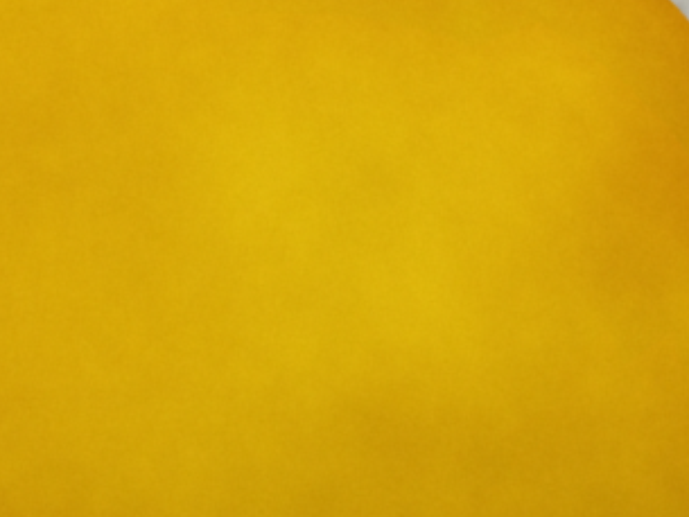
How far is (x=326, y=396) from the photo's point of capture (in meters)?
0.055

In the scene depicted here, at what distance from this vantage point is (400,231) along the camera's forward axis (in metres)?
0.055

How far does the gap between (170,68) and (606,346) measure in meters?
0.022

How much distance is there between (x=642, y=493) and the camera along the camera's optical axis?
5.9 centimetres

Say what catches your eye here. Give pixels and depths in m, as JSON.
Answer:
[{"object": "orange toy fruit", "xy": [249, 281], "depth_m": 0.054}]

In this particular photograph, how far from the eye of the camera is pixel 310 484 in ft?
0.180

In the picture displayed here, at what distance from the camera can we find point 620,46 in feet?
0.201

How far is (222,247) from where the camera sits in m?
0.054

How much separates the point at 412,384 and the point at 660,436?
12mm

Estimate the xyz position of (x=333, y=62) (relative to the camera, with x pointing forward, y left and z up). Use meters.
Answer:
(0.056, 0.000, 0.008)

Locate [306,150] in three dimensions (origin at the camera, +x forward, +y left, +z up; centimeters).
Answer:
(5.5, 0.2, 0.4)

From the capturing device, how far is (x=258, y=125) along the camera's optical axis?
5.5 centimetres

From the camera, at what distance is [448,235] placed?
0.055m
